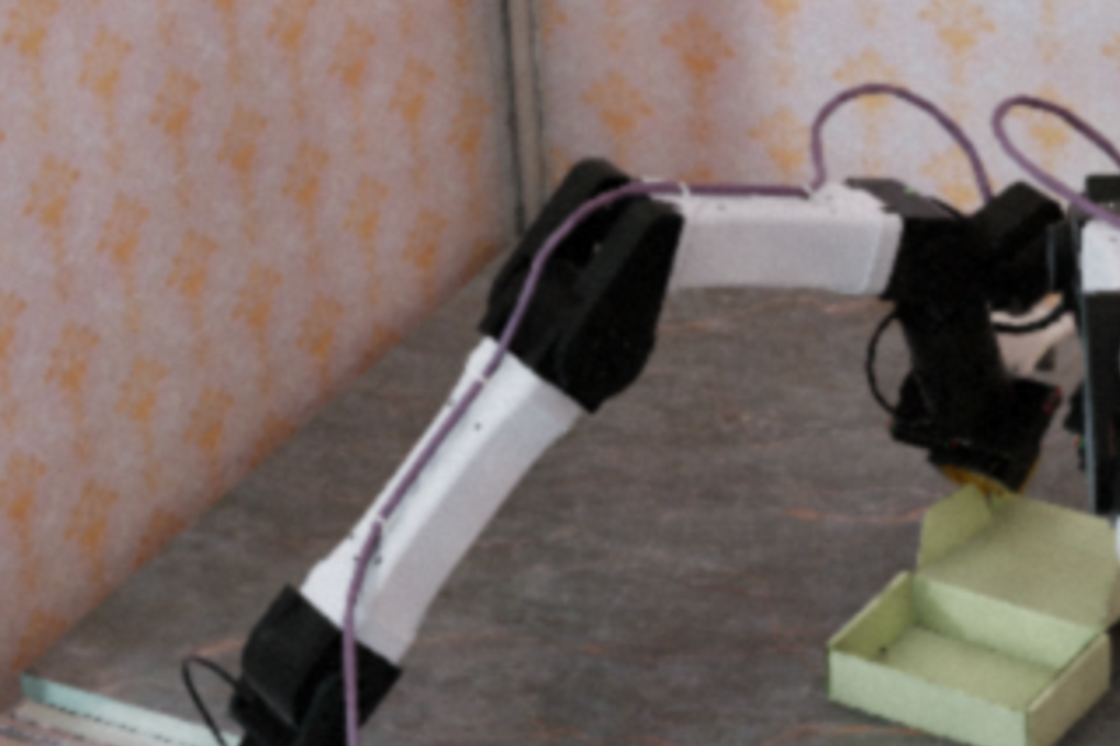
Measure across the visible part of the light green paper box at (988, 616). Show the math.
True size ≈ 15.7 cm
Edges: (887, 584), (1109, 655)
Size in pixels = √((1109 − 887)² + (655 − 584)²) = 233 px
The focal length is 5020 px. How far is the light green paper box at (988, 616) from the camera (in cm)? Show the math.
Distance from the camera = focal length × true size / size in pixels = 5020 × 15.7 / 233 = 338.3 cm
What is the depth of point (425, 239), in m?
3.727
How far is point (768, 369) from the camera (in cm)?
358.6
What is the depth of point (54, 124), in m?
3.275
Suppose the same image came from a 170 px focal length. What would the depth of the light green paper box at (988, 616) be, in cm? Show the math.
Distance from the camera = focal length × true size / size in pixels = 170 × 15.7 / 233 = 11.5 cm
